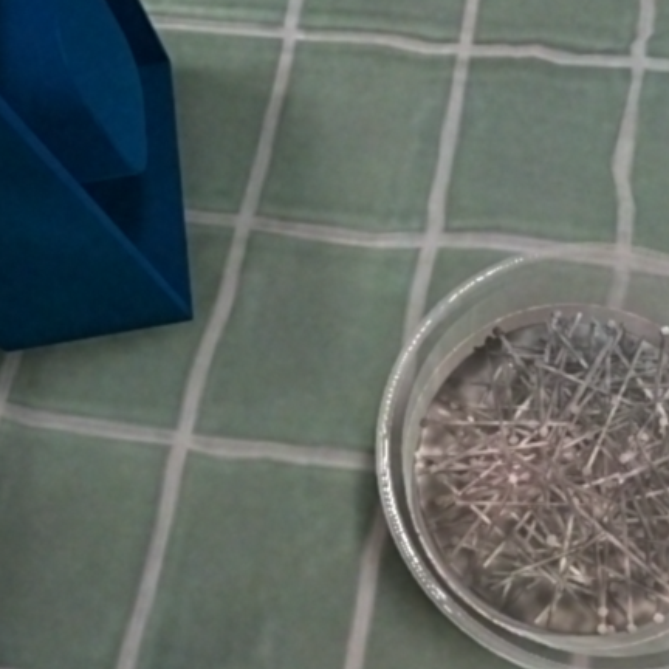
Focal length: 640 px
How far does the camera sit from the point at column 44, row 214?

Roughly 10 centimetres.

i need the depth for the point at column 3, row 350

Roughly 13 centimetres.

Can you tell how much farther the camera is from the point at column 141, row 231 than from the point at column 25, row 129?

Roughly 6 centimetres.

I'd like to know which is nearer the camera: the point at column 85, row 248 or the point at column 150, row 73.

The point at column 85, row 248.

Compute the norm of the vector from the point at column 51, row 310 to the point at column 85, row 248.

Roughly 2 centimetres.

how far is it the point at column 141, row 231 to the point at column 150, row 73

Roughly 4 centimetres.

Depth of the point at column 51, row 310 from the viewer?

Roughly 12 centimetres.

